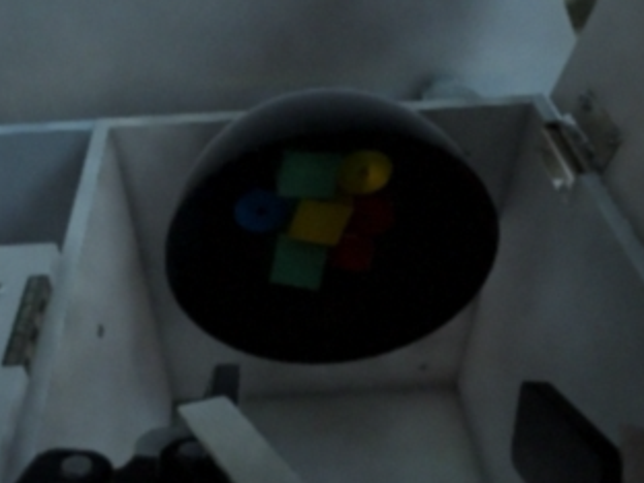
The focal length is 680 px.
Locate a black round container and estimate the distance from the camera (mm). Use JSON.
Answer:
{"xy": [294, 323], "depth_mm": 429}

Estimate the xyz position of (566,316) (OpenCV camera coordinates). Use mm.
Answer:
(126, 39, 366)

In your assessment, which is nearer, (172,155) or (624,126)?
(624,126)

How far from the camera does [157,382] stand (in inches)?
19.38

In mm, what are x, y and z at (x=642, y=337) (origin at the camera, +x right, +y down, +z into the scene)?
(132, 39, 296)

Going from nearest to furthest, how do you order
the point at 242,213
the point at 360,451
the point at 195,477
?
1. the point at 195,477
2. the point at 242,213
3. the point at 360,451

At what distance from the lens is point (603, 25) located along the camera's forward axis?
13.87 inches

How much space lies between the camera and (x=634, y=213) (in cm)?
31.9

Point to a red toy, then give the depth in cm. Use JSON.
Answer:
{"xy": [360, 259], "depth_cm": 41.4}

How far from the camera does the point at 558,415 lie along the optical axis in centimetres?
14.6

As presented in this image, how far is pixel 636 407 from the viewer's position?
30.5 centimetres

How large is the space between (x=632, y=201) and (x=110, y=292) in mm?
259

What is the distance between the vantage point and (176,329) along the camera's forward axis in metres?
0.497

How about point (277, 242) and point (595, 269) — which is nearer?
point (595, 269)

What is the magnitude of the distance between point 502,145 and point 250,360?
25.2cm

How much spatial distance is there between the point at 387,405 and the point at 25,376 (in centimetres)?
36.8

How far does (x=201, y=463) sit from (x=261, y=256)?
32.7 centimetres

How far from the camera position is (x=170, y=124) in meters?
0.373

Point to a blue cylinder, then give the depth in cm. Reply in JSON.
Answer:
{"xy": [265, 209], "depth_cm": 40.0}

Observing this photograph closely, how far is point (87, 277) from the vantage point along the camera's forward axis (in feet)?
1.011

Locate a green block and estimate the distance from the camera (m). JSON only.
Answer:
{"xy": [279, 261], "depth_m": 0.403}

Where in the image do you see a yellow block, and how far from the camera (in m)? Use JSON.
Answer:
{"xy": [329, 221], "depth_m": 0.391}
